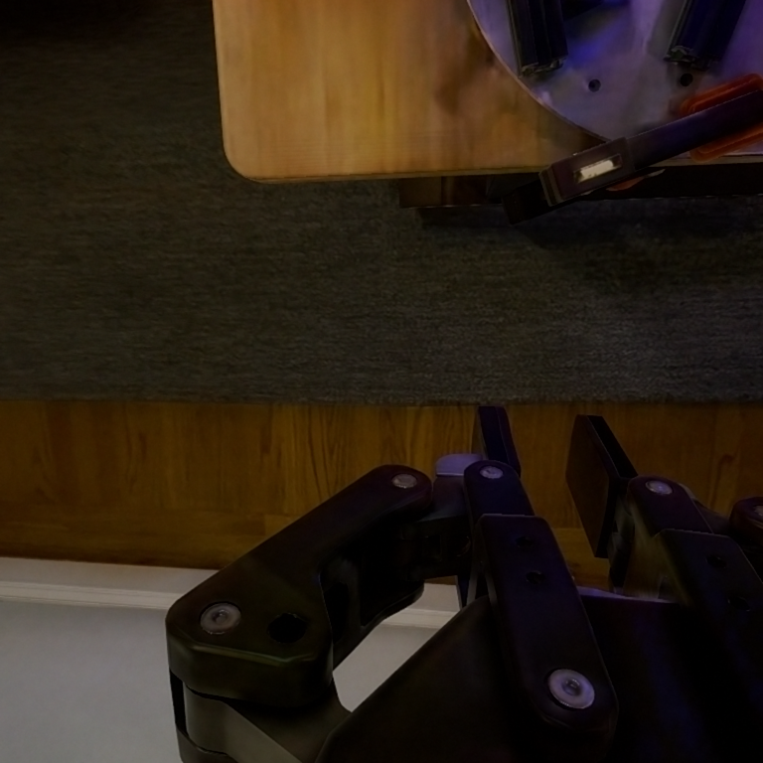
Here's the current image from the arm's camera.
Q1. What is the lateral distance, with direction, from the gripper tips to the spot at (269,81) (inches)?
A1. Left: 5 in.

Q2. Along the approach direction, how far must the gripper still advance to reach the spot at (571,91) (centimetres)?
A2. 15 cm.

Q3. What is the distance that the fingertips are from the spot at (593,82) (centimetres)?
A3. 20 cm.

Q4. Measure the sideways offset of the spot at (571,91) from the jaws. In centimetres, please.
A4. Right: 3 cm.

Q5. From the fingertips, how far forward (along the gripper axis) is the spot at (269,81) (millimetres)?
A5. 167 mm.

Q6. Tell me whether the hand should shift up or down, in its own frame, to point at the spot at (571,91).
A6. Up.

